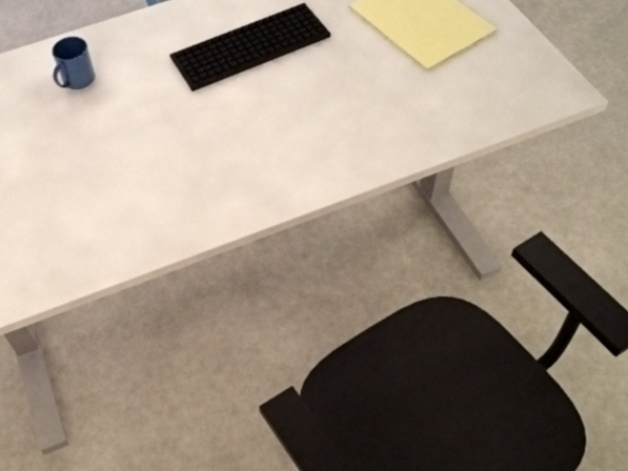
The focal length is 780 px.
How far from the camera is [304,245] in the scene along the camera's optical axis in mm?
2382

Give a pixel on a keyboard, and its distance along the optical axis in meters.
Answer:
(276, 41), 1.814 meters

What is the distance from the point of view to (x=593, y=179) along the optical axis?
8.311 ft

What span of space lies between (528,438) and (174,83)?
1.056 m

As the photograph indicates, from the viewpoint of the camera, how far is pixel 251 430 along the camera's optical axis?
2052 millimetres

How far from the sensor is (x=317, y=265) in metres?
2.343

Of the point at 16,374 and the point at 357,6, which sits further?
the point at 16,374

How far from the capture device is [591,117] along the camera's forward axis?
2681mm

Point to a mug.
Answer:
(73, 76)

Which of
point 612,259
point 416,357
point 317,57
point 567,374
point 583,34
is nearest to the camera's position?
point 416,357

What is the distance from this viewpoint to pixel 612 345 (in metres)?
1.440

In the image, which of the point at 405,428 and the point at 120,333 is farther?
the point at 120,333

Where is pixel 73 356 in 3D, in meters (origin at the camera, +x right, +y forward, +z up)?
(-0.680, 2.160, -0.344)

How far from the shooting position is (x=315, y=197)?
1.583 m

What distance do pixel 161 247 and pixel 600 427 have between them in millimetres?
1252

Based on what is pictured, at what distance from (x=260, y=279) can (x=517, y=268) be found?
0.743 m

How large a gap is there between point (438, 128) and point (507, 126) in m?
0.143

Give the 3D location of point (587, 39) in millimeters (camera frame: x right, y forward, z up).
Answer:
(965, 2893, 699)

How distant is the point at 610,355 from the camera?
7.194 ft
